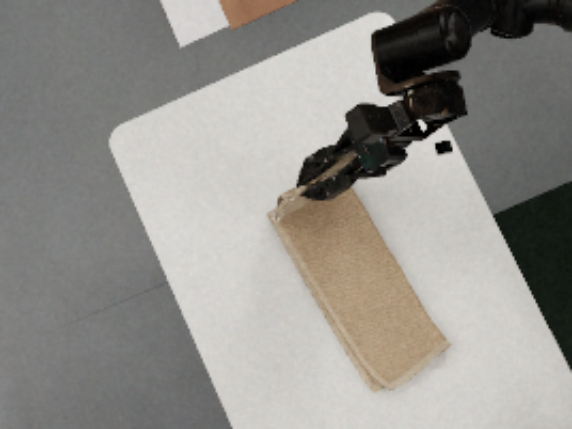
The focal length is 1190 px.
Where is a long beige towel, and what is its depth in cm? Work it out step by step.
Position in the image: (310, 237)
Edges: (316, 302), (396, 259)
Apparent size = sqrt((396 - 316)^2 + (302 - 259)^2) = 91 px
Actual size: about 16.7 cm
Distance = focal length * actual size / apparent size = 1190 * 16.7 / 91 = 218.4 cm
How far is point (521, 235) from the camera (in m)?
2.672
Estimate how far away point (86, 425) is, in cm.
303.0
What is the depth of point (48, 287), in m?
3.099
